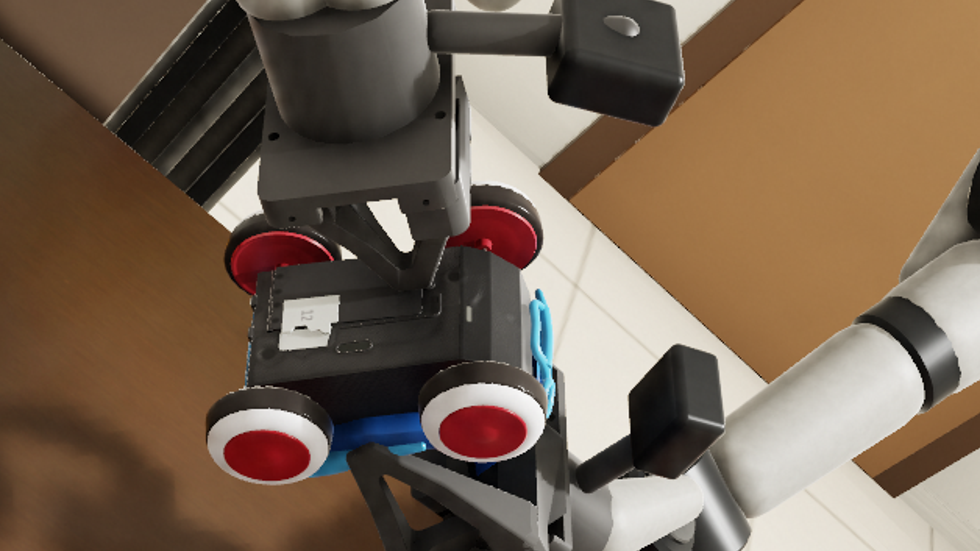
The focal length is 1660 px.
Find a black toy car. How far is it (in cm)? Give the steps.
Position in the image: (311, 302)
Edges: (248, 339), (552, 325)
Span in the image = sqrt((552 - 248)**2 + (339 - 325)**2) = 304 px
Actual span ~ 12.0 cm
Depth = focal length * actual span / span in the image = 1660 * 12.0 / 304 = 65.5 cm
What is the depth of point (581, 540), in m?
0.742
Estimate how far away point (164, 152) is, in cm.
125.5
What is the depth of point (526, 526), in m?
0.674
